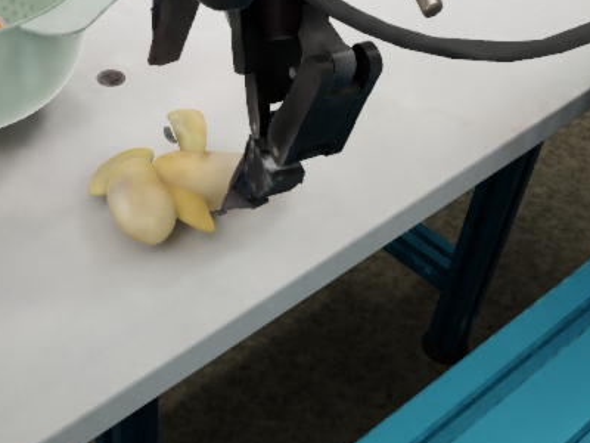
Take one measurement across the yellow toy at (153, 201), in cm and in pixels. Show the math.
True span ≈ 6.7 cm
Edge pixels: (121, 230), (210, 150)
Apparent span = sqrt((210 - 121)^2 + (230 - 150)^2) = 120 px
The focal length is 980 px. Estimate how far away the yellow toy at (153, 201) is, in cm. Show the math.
Distance = focal length * true span / apparent span = 980 * 6.7 / 120 = 54.7 cm
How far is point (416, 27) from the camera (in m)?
0.687
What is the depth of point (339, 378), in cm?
140.6
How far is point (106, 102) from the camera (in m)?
0.624
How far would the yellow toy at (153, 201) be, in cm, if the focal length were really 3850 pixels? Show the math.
Distance = focal length * true span / apparent span = 3850 * 6.7 / 120 = 215.0 cm
